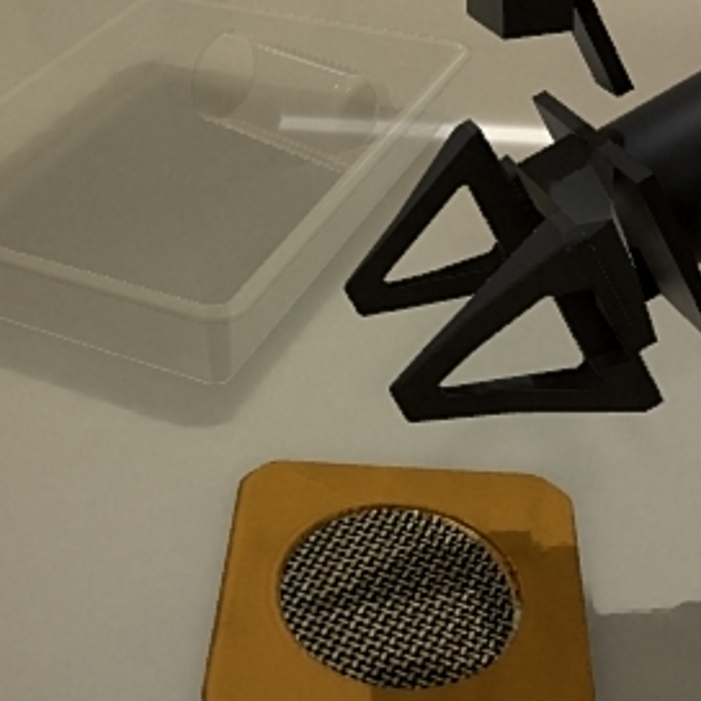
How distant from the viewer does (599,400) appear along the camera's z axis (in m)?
0.428

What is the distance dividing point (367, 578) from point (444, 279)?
5.31 inches

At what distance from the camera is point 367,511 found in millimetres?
590

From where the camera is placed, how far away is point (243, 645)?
0.527 meters

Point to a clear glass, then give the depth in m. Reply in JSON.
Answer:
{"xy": [235, 63], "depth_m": 0.822}

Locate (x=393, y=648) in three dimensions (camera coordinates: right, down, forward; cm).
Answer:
(1.6, 11.5, 53.2)

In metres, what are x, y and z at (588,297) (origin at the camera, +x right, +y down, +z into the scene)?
(0.072, -0.017, 0.416)

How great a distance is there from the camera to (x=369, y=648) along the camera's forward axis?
0.532 m

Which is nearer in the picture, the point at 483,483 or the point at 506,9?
the point at 506,9

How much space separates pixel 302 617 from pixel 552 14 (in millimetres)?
262

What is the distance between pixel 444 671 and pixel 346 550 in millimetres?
72

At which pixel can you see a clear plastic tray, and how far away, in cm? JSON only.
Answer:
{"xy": [81, 189], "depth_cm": 81.1}

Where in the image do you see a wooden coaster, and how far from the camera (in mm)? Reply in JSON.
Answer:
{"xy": [333, 552], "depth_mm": 571}

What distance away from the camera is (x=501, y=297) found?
0.411m

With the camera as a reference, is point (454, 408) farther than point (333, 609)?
No

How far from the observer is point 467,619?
21.41 inches

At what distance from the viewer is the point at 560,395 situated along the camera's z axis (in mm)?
429

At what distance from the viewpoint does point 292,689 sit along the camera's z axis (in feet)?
1.677

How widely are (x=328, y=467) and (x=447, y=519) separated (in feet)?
0.191

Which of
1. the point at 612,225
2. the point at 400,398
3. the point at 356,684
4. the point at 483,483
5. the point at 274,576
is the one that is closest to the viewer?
the point at 612,225
